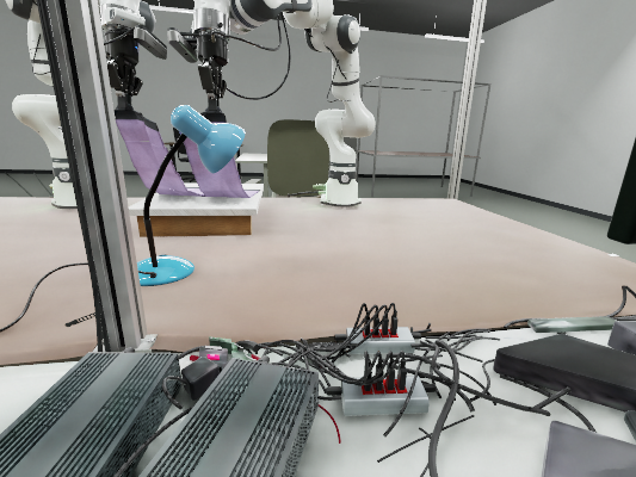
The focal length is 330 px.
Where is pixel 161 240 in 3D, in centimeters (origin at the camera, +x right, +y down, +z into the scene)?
(-44.8, 0.5, 99.6)

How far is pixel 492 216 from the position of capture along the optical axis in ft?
4.497

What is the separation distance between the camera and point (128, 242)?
1.557 feet

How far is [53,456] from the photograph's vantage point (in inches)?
11.58

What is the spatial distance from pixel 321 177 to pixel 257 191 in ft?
4.269

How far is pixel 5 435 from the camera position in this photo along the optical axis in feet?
1.031

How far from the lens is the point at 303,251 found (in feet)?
3.037

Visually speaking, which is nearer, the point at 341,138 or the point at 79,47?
the point at 79,47

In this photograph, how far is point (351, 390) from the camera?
39.8cm

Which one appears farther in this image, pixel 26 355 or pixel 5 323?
pixel 5 323

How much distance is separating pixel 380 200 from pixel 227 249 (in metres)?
0.932

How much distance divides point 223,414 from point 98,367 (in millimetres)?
172

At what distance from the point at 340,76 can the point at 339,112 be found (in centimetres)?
13.5

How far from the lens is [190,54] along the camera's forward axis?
2.976ft

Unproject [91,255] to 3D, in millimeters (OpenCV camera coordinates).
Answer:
(-282, 22, 437)

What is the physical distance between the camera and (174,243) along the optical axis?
968 millimetres

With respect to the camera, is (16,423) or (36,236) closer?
(16,423)

